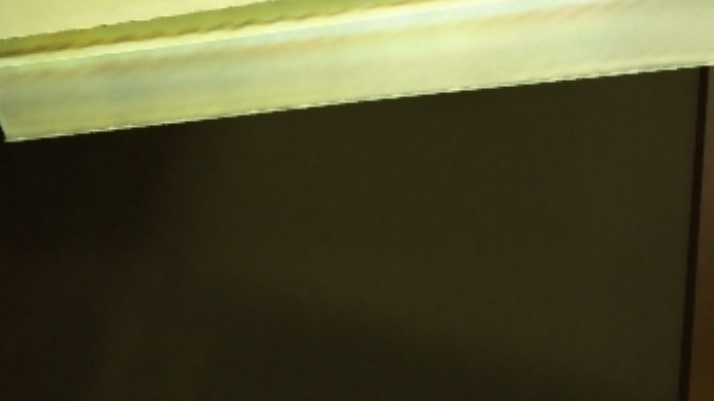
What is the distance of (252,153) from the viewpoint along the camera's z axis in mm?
630

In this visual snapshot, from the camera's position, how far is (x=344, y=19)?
46.9 centimetres

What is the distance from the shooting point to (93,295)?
1.929ft

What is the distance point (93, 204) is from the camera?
2.017 ft

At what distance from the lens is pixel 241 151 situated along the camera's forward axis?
63.1 cm

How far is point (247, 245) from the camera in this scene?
1.973ft

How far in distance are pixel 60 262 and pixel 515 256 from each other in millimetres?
133

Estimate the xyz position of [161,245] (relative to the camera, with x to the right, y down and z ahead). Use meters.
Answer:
(-0.058, 0.013, 0.602)

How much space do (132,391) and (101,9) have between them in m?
0.122

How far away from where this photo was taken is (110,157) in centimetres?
63.0

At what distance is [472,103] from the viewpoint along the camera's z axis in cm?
64.5

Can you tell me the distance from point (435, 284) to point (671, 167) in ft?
0.286

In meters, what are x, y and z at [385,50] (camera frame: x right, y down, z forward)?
(0.007, -0.035, 0.471)

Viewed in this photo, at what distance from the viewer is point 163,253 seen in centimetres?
59.9

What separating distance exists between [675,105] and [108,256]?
0.603 ft

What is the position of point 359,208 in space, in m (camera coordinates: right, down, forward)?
(0.001, 0.002, 0.612)
